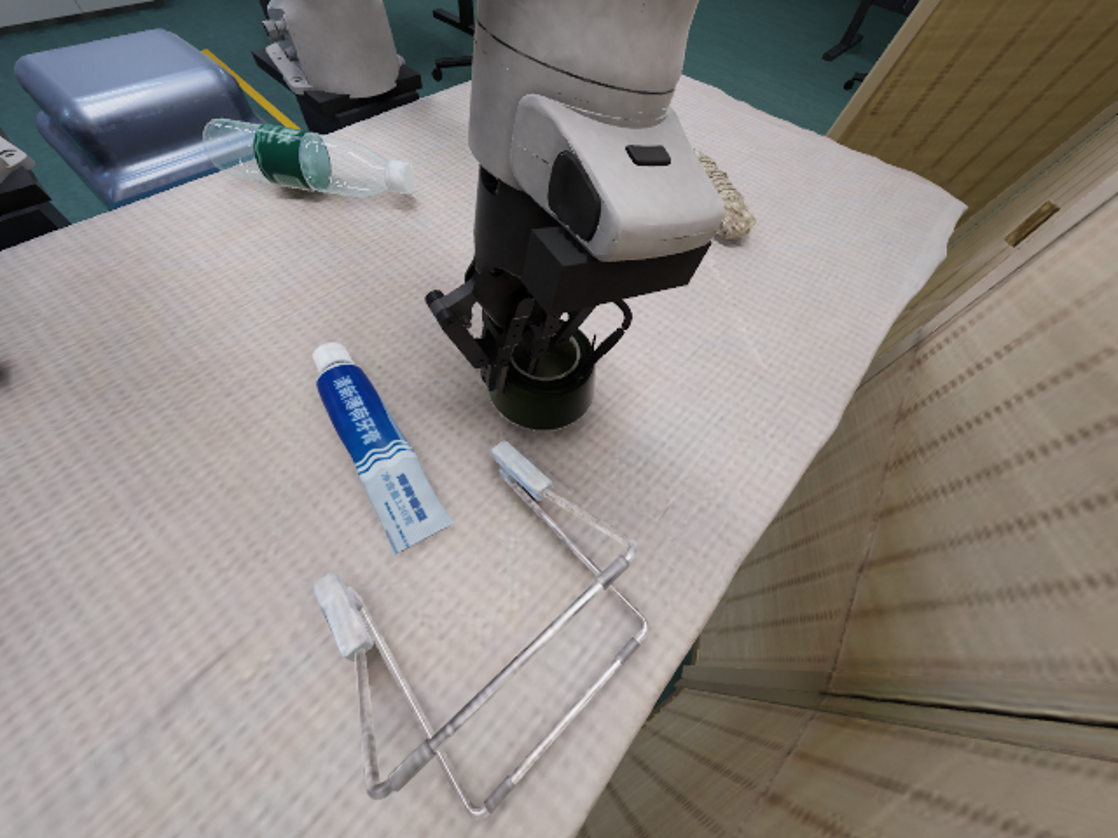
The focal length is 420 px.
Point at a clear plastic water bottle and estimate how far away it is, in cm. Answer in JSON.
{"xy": [322, 154], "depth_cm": 46.3}
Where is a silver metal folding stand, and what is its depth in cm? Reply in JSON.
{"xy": [339, 610], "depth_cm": 24.9}
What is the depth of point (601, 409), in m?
0.385
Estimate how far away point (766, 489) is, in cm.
35.8
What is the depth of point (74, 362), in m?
0.364
